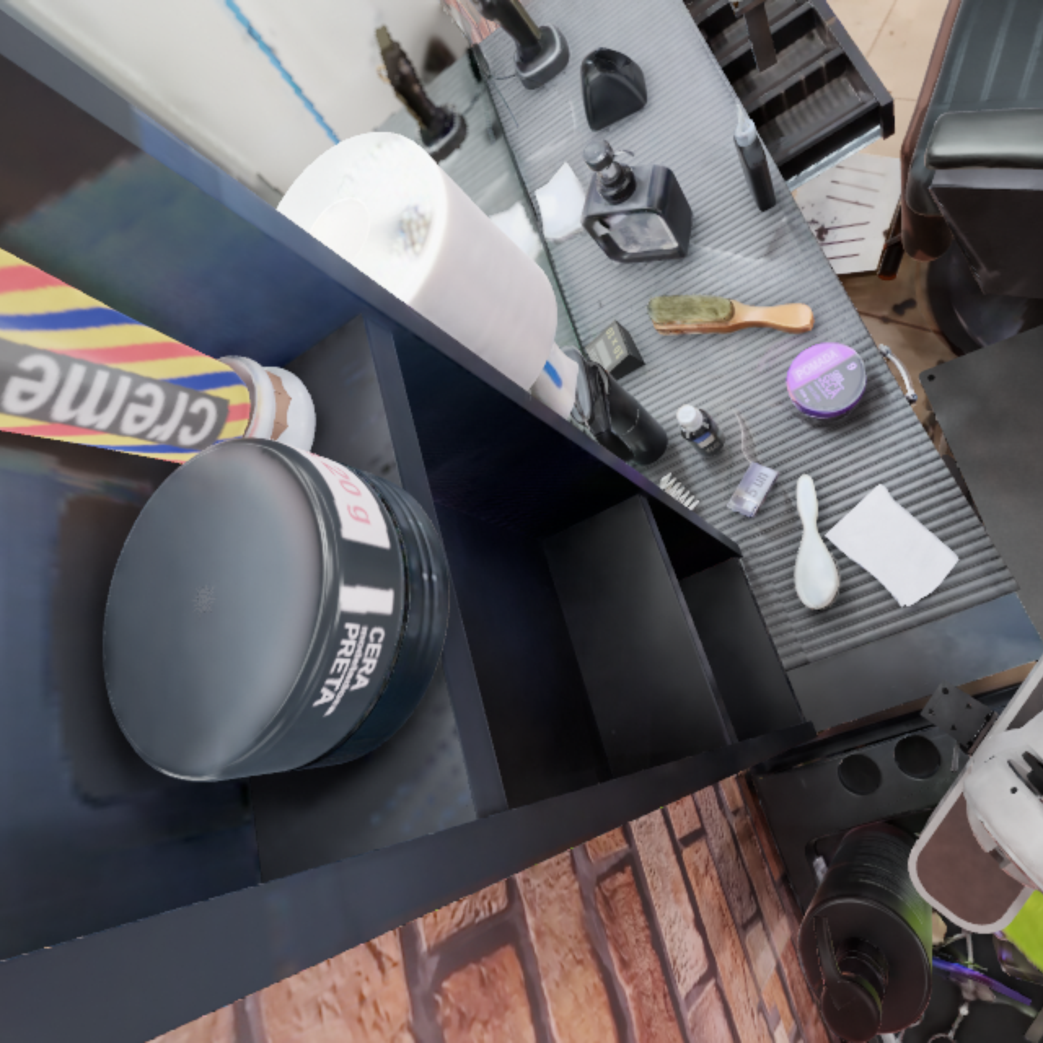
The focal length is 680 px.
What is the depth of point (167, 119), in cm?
31.9
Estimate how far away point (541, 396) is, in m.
0.389
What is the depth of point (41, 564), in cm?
19.4
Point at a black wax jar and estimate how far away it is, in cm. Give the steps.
Location: (225, 558)
Endpoints: (197, 781), (307, 451)
Apparent size = √((307 − 197)² + (781 − 451)²) = 348 px
Actual size ≈ 8.6 cm
Depth = focal length × actual size / apparent size = 680 × 8.6 / 348 = 16.8 cm
